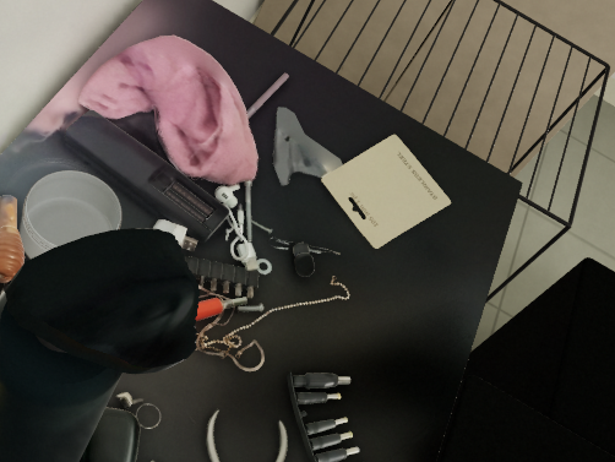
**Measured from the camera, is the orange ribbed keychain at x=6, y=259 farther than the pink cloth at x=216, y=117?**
no

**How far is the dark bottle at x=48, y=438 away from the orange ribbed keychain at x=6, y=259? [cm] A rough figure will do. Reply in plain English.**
Measured point to point, the dark bottle at x=48, y=438 and the orange ribbed keychain at x=6, y=259 are 22 centimeters apart.

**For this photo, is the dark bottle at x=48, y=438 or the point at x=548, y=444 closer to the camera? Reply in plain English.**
Comparing the dark bottle at x=48, y=438 and the point at x=548, y=444, the smaller distance from the camera belongs to the dark bottle at x=48, y=438.

